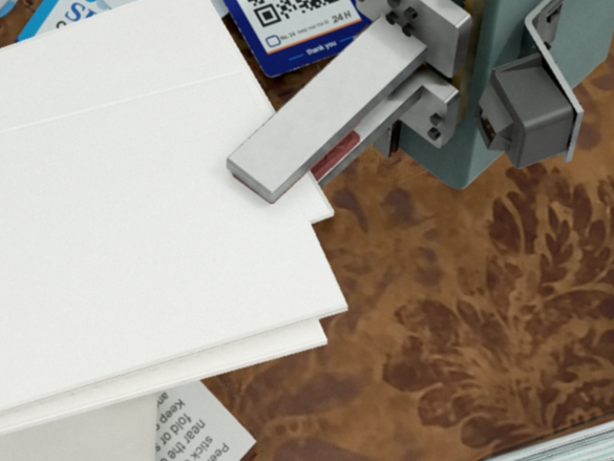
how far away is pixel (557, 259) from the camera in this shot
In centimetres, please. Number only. 88.9
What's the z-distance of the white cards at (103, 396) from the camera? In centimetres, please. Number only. 62.3
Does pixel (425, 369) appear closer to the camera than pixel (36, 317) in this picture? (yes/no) no
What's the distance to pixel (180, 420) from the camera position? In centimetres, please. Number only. 85.3
